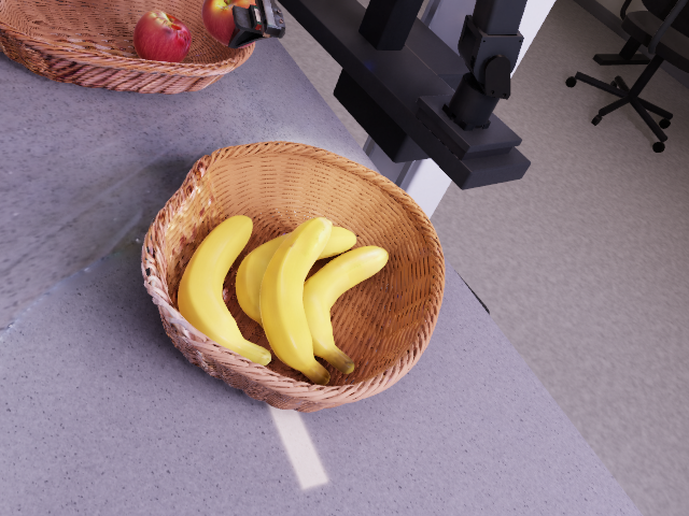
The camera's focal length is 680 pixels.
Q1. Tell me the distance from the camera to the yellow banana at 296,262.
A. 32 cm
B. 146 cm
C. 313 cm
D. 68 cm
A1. D.

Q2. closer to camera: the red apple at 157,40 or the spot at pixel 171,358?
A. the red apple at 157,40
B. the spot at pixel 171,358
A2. B.

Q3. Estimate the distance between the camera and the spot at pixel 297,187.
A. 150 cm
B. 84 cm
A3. B.

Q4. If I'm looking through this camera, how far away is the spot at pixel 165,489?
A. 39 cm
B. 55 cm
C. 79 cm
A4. B.

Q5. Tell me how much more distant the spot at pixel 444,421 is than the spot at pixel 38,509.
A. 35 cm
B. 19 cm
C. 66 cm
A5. B.

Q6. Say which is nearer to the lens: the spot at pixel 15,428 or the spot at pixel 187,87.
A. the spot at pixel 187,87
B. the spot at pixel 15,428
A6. B.

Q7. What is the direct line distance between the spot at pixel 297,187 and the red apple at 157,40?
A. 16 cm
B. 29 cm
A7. B.

